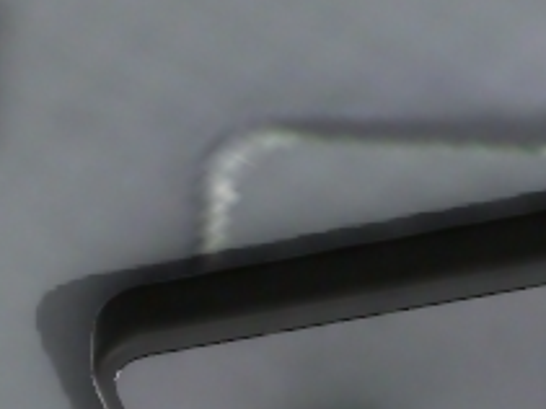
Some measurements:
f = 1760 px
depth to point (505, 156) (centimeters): 19.8
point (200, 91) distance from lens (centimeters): 19.0
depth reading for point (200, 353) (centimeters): 20.2
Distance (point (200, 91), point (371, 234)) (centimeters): 2.9
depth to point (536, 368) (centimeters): 20.6
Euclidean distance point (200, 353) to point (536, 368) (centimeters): 3.9
